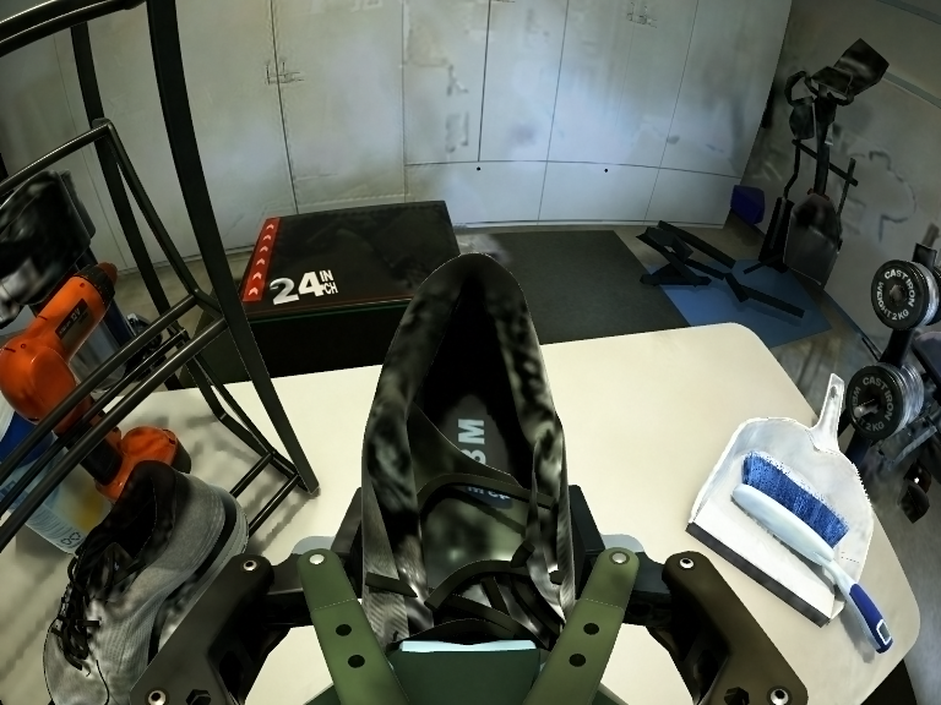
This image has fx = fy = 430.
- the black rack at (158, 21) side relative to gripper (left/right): left
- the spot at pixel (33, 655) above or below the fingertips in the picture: below
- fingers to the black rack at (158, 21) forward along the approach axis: 1.2 cm
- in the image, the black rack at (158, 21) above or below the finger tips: above
